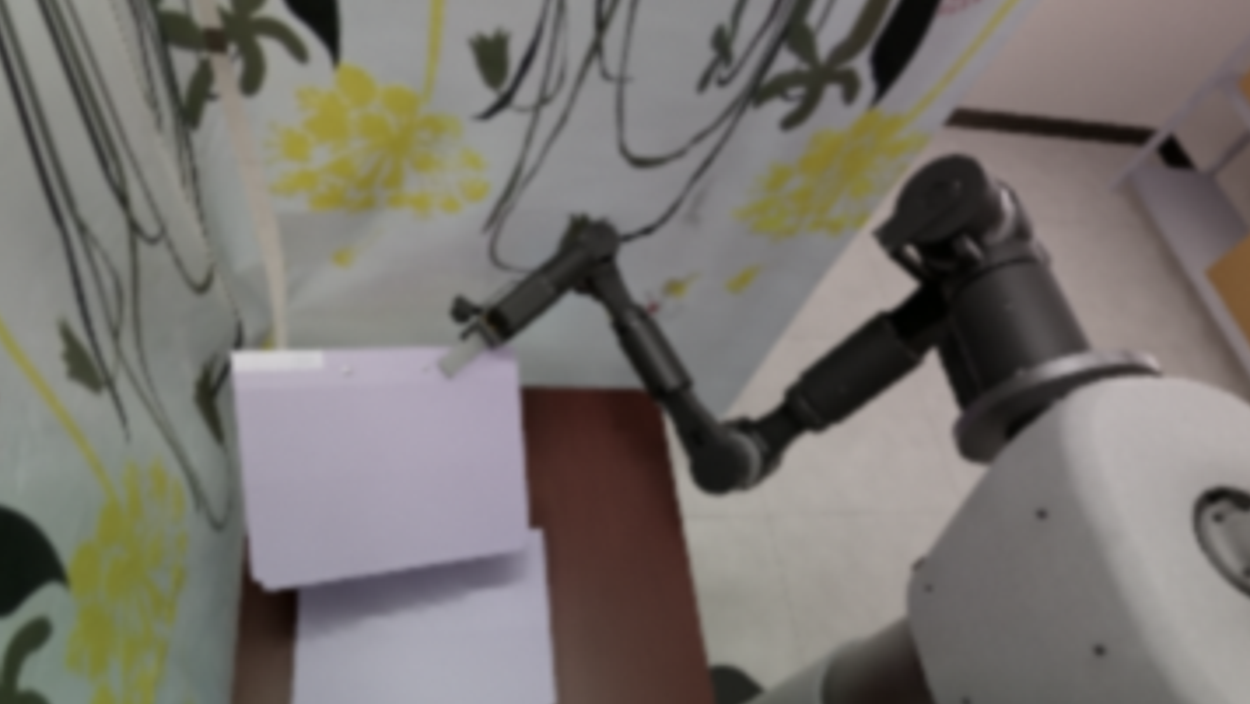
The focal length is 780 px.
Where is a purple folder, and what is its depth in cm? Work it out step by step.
Location: (397, 443)
Edges: (241, 470), (524, 450)
Size in the image = √((524 − 241)² + (470 − 450)²) = 284 px
Actual size ≈ 31.9 cm
Distance = focal length × actual size / size in the image = 780 × 31.9 / 284 = 87.6 cm
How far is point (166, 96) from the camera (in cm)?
67.8
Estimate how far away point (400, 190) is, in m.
0.983
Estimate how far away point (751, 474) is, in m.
1.033
